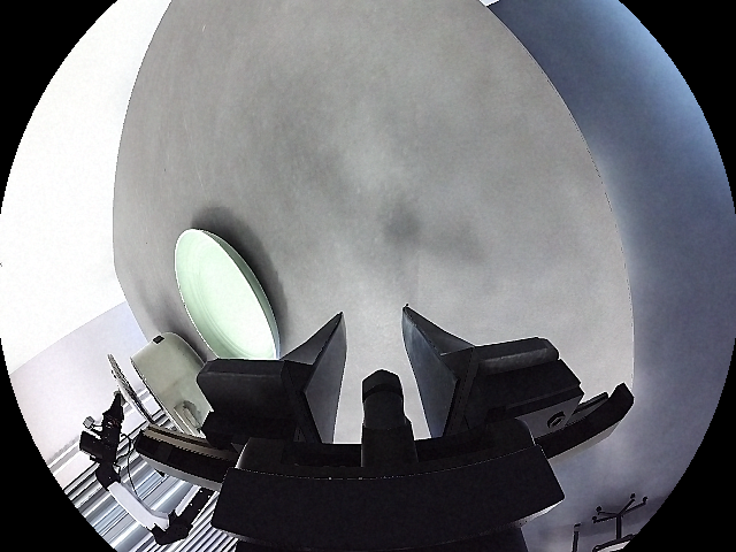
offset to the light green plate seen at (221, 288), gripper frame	Left by 17.4 cm, down by 4.4 cm, forward by 13.3 cm.
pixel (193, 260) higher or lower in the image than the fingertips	Higher.
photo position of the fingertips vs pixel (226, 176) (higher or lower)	Lower.
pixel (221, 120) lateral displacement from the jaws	Left by 13.9 cm.
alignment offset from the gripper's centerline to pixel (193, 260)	Left by 22.3 cm, down by 1.4 cm.
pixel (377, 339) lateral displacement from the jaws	Right by 0.6 cm.
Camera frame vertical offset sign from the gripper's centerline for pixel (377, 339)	Down.
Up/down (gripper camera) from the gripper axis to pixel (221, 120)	Up.
